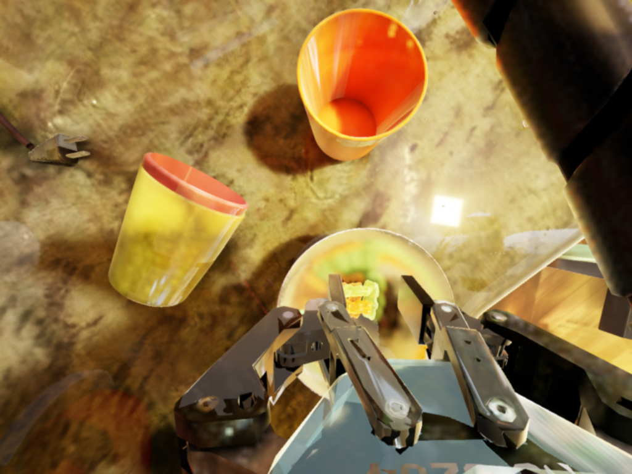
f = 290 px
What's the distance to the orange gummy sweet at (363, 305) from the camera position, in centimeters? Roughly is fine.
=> Approx. 23 cm
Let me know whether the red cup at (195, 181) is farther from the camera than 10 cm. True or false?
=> True
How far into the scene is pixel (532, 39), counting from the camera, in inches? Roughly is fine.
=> Approx. 1 in
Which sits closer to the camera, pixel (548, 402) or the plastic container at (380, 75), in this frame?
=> Pixel (548, 402)
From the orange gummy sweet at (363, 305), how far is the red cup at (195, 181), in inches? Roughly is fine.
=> Approx. 7 in
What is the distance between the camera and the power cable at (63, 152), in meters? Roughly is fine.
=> Approx. 0.23 m
